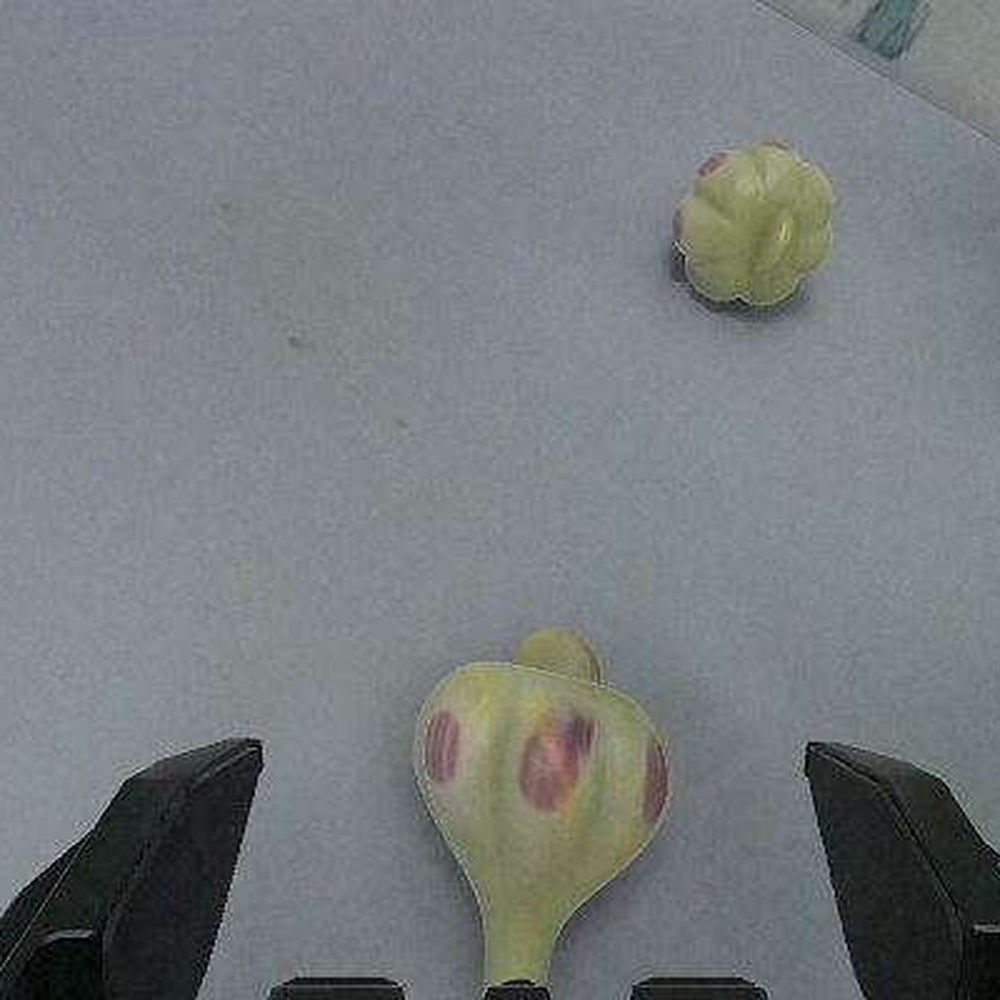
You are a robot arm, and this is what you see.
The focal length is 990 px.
To touch the garlic bulb at column 528, row 781, the robot must shift its gripper 0.000 m right, 0.033 m down and 0.039 m forward.
The depth of pixel column 703, row 168 is 0.364 m.
Aiming the end effector at pixel column 703, row 168 requires, in the camera image, a move up.
The side offset from the fingertips to pixel column 703, row 168 works out to 0.064 m right.
